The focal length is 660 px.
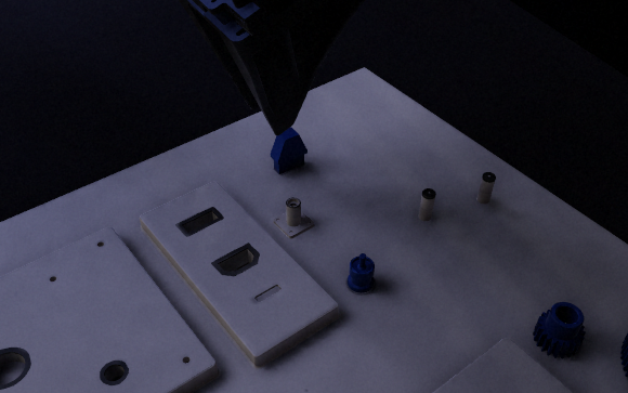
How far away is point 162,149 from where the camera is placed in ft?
1.421

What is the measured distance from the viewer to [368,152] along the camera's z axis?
0.423 m

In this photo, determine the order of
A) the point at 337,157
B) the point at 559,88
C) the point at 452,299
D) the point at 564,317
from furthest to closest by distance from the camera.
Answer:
the point at 559,88, the point at 337,157, the point at 452,299, the point at 564,317

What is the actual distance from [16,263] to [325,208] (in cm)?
17.1

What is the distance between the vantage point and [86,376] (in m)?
0.293

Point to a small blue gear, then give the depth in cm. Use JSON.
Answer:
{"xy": [555, 338], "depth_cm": 30.7}

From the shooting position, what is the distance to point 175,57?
1.691ft

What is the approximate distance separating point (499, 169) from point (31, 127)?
12.24 inches

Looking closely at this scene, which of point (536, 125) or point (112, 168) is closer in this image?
point (112, 168)

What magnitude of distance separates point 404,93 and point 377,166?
9.3cm

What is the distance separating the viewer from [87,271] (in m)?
0.337

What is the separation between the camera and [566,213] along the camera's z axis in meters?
0.383

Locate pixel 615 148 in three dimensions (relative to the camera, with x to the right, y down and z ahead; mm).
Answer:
(202, -32, 438)

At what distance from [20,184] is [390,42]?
29.8cm

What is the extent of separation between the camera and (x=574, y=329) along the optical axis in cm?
30.0

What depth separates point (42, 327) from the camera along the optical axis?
31.2 centimetres

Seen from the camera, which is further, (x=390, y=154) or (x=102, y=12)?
(x=102, y=12)

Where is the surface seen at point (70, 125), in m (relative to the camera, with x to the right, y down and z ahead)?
(-0.165, -0.048, 0.452)
